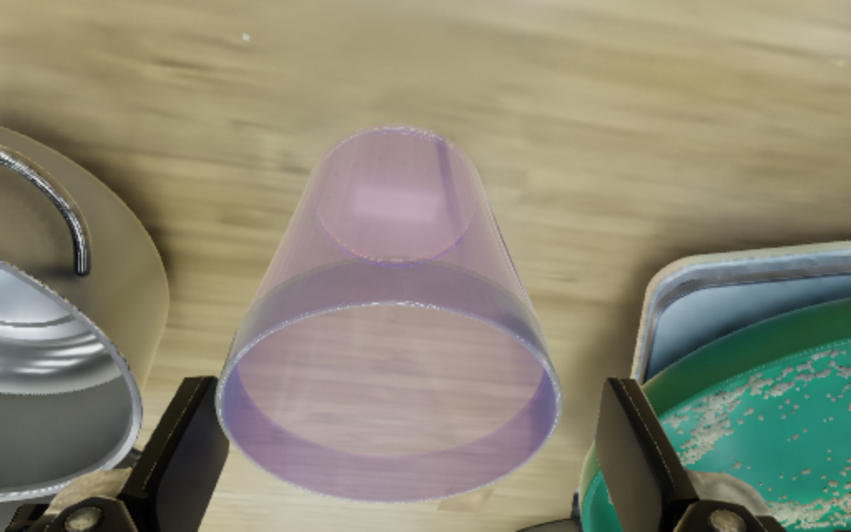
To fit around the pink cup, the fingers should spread 7.0 centimeters.
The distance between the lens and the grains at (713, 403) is 22.4 centimeters.
